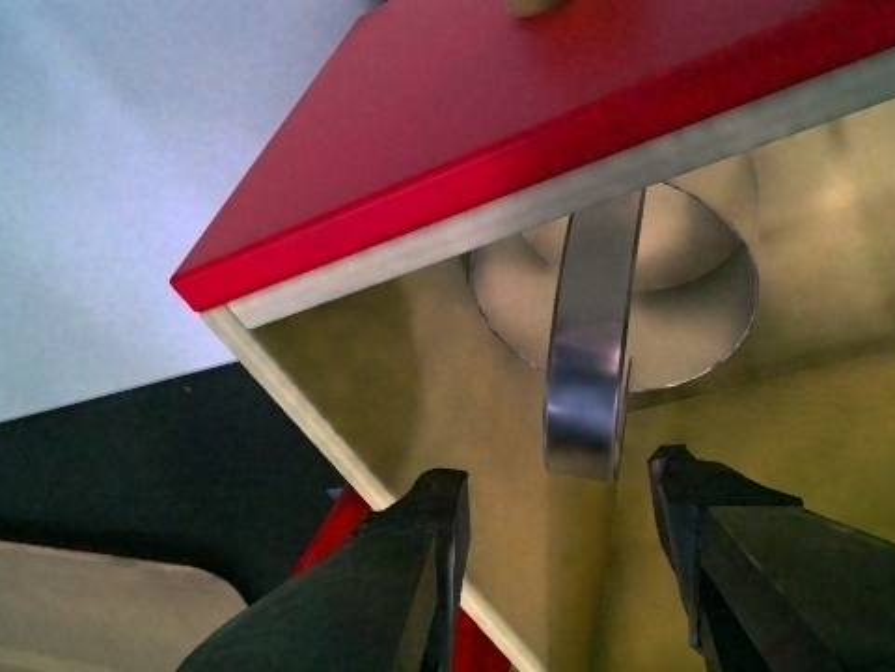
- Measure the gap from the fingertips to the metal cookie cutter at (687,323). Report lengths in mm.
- around 72mm
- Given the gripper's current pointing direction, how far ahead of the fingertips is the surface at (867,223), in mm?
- around 65mm
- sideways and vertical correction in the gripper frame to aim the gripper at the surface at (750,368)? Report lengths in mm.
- right: 55mm, then down: 25mm
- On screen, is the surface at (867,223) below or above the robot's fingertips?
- above
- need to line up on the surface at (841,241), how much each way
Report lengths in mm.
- right: 66mm, then up: 13mm
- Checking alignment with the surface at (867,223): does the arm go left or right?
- right
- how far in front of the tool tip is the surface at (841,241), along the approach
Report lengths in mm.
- around 67mm
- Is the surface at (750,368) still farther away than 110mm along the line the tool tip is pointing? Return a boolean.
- false
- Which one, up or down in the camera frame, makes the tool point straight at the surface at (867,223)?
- up
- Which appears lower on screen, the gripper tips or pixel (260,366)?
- the gripper tips
